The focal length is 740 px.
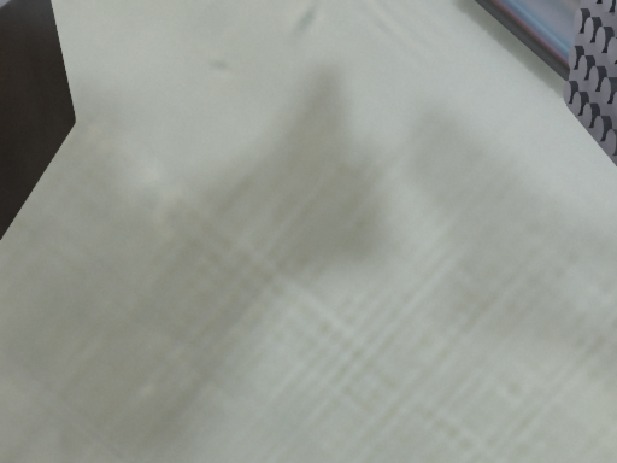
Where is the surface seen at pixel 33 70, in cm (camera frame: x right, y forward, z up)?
(-3.3, 8.8, 1.9)

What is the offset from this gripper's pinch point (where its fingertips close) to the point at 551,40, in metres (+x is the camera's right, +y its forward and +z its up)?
(0.065, 0.092, 0.021)

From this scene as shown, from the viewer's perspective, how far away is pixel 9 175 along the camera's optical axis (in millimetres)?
80

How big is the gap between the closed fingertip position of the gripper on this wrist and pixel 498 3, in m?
0.110

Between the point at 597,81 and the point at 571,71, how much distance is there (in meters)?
0.012

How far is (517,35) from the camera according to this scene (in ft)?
0.690

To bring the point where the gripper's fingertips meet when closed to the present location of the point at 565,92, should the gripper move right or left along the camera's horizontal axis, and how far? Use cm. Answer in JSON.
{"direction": "right", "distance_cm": 3.4}

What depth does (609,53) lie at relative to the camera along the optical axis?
86mm

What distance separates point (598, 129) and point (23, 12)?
6.9 cm

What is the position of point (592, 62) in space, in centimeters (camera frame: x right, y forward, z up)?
(3.5, 9.3, 2.1)

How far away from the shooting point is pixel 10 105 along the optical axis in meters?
0.081

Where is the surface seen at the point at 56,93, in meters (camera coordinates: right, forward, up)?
(-0.033, 0.096, 0.018)

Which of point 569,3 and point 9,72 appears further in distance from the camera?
point 569,3

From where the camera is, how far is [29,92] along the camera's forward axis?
0.285ft

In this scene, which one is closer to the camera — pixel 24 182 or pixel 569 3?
pixel 24 182

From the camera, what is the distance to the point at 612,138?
0.281ft

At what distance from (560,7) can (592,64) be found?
11.7cm

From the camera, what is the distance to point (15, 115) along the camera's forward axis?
0.082 m

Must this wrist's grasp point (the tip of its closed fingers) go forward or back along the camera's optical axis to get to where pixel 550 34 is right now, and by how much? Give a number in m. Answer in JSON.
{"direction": "forward", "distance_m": 0.092}

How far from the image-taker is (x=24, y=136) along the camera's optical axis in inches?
3.34

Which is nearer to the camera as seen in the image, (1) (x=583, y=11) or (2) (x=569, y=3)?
(1) (x=583, y=11)

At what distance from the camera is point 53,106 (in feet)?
0.312

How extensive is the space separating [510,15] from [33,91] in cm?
14.9
